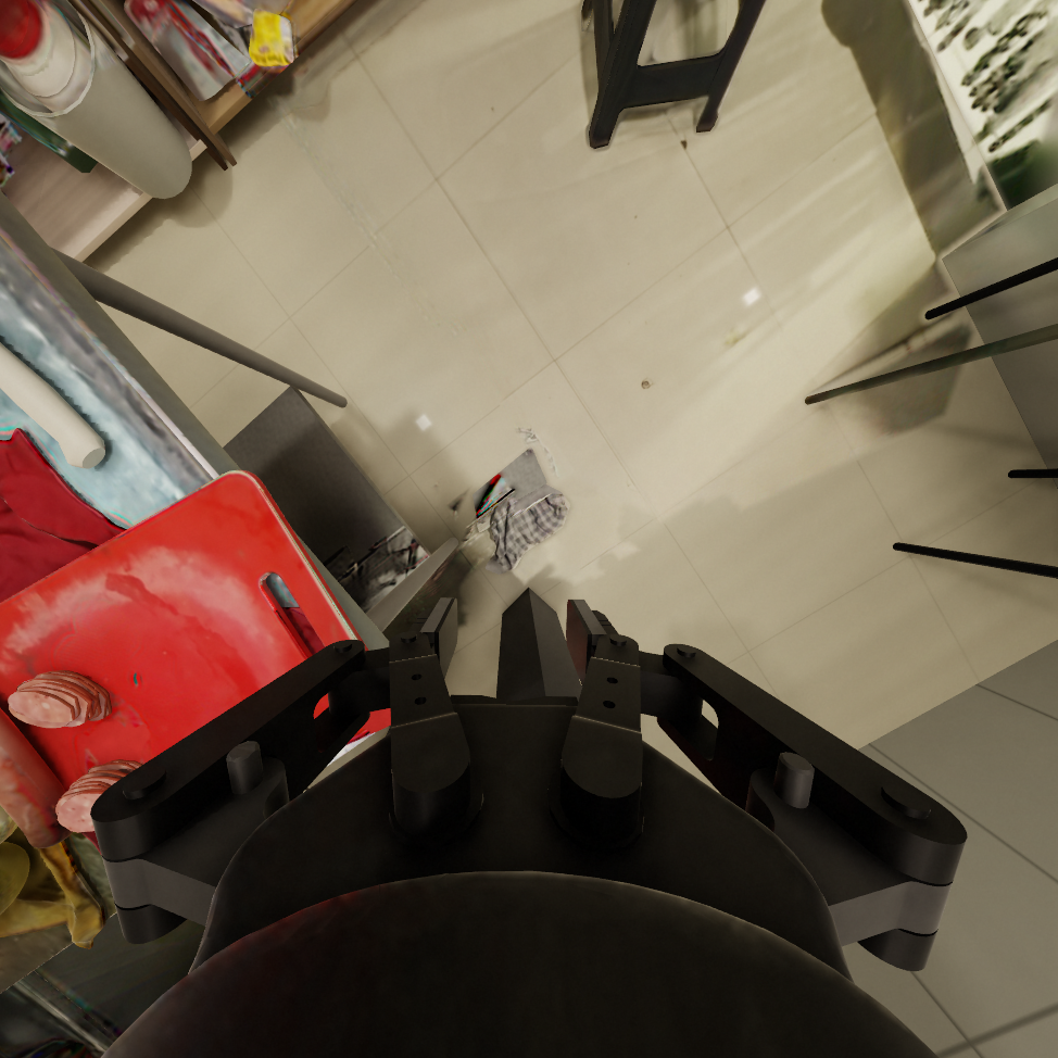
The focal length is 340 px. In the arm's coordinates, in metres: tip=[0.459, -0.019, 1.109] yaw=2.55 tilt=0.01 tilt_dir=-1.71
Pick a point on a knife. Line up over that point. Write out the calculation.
Knife: pixel (52, 419)
Going straight down, the gripper lands at: (511, 500)
Gap right in the picture: about -0.362 m
Gap up in the picture: about 0.110 m
Picture right, in the arm's axes = (cos(yaw), sin(yaw)) = (cos(2.55), sin(2.55)) = (-0.830, 0.558)
Picture up, in the arm's axes = (-sin(yaw), cos(yaw)) = (-0.558, -0.830)
Move = gap right * picture right + gap up * picture up = -0.362 * (-0.830, 0.558) + 0.110 * (-0.558, -0.830) = (0.239, -0.293) m
New position = tip + move = (0.459, -0.019) + (0.239, -0.293) = (0.698, -0.312) m
Length of the move = sqrt(0.239^2 + (-0.293)^2) = 0.378 m
Lined up to begin with (within 0.02 m)? 0.378 >= 0.02, so no
